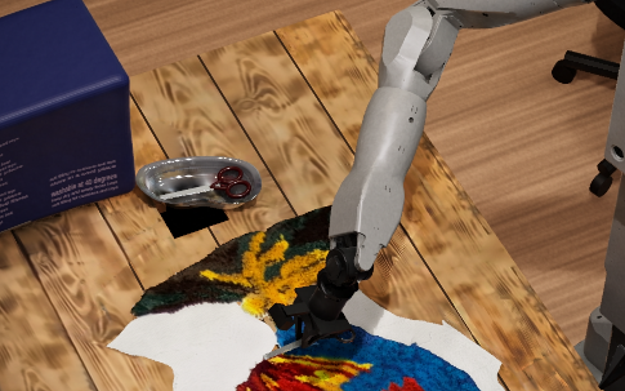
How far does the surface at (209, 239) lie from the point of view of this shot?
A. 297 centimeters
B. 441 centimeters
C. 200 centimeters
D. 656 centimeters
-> B
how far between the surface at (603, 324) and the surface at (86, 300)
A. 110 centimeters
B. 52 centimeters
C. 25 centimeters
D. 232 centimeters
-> A
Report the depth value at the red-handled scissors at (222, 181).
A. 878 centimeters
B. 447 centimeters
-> B
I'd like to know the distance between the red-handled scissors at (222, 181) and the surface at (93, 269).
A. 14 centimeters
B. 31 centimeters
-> B
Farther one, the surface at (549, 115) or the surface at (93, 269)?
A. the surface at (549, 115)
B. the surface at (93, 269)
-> A
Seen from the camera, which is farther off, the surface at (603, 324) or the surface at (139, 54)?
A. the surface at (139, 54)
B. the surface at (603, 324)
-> A
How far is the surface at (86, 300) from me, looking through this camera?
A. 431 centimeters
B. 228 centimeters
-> A
